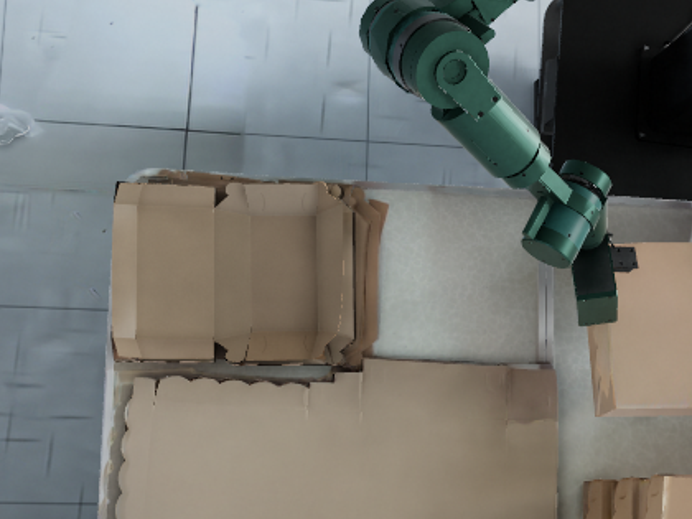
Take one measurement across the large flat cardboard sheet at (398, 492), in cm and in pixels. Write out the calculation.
True span ≈ 58.0 cm
Edge pixels: (122, 490), (556, 494)
Span in the image = √((556 - 122)² + (494 - 490)²) = 434 px
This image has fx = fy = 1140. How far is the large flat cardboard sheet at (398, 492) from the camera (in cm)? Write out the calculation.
Depth = focal length · true span / span in the image = 1140 · 58.0 / 434 = 152.4 cm
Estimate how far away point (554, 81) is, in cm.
203.4
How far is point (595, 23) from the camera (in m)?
2.018
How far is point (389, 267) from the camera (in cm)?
158.9
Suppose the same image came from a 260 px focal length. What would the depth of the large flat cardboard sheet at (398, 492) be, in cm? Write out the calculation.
Depth = focal length · true span / span in the image = 260 · 58.0 / 434 = 34.7 cm
